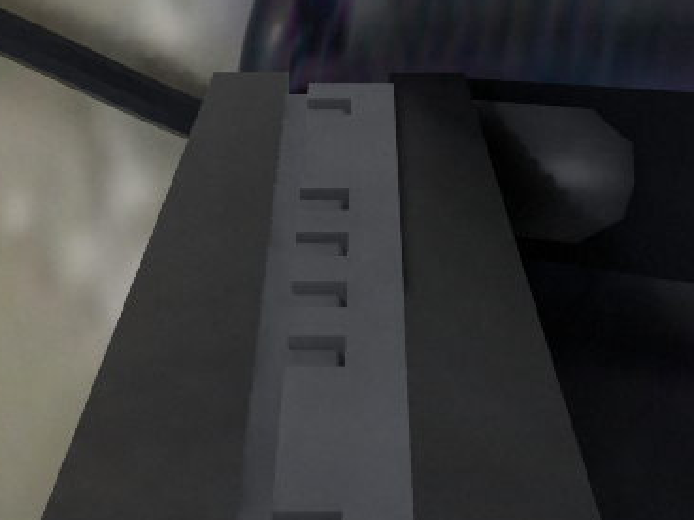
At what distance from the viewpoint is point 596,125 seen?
0.243 feet

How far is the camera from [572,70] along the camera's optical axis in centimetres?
7.6

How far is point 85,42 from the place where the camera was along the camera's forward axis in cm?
11.6

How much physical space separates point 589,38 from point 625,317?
1.3 centimetres

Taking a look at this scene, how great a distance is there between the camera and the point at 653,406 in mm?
74

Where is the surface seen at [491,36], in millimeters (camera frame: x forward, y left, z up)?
(80, -7, 11)

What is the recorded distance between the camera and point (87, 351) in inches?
4.64

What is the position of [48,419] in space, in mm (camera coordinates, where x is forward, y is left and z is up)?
(119, 23, -12)

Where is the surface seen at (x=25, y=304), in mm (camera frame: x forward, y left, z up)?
(119, 24, -3)

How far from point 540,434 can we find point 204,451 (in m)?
0.010

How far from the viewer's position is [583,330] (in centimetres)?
7.6

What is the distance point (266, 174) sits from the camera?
0.065m

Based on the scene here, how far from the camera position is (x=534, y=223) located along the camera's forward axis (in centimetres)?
7.5

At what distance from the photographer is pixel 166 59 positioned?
0.114 meters
